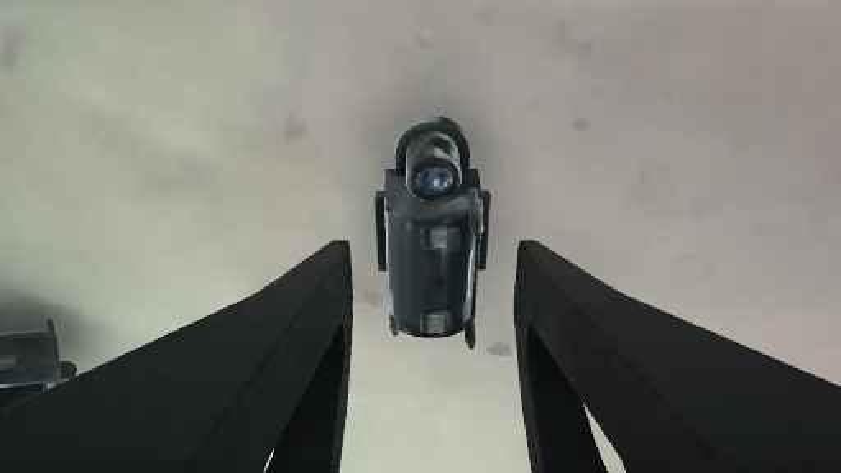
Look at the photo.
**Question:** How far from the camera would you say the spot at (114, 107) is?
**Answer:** Approx. 11.8 centimeters

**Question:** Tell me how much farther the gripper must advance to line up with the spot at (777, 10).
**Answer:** Approx. 0.8 centimeters

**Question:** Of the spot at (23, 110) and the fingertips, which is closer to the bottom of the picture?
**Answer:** The fingertips

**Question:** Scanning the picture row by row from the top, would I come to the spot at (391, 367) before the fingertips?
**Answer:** No

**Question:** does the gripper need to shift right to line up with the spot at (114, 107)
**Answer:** No

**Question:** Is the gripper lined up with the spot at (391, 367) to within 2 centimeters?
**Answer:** No

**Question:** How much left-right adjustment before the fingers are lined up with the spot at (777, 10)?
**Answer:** 5.0 centimeters to the right

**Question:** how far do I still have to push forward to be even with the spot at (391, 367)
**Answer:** Approx. 1.6 centimeters

